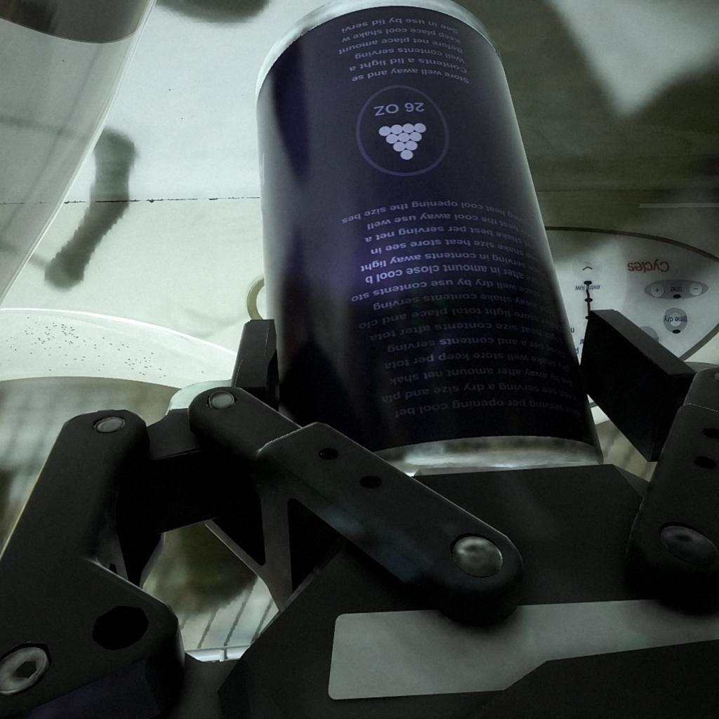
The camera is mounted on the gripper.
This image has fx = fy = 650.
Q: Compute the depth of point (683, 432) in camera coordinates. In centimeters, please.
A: 9.8 centimeters
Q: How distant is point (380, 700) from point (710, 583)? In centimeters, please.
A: 3.9 centimeters
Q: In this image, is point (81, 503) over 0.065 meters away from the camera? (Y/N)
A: Y
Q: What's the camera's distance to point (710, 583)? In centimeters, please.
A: 7.3 centimeters
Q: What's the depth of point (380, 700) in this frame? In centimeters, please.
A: 6.6 centimeters
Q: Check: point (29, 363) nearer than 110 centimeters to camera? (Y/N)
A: Y
